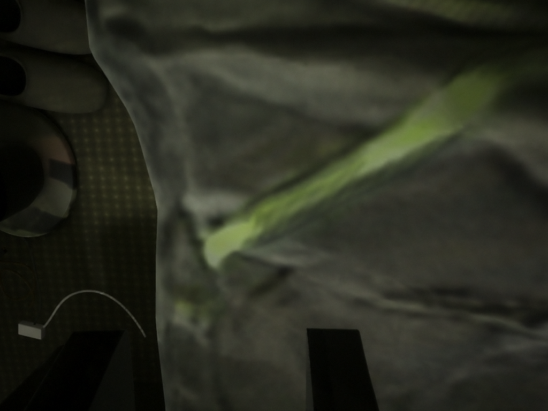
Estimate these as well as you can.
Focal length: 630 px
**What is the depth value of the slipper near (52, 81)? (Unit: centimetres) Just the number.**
121.0

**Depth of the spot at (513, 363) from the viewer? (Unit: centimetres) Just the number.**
16.9

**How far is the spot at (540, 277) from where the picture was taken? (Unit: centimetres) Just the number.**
14.1

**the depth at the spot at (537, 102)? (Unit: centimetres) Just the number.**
13.2

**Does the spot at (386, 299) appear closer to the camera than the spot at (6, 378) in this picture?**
Yes.

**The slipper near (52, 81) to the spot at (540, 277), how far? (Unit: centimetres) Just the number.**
120.3

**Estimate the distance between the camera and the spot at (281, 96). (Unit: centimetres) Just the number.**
15.3

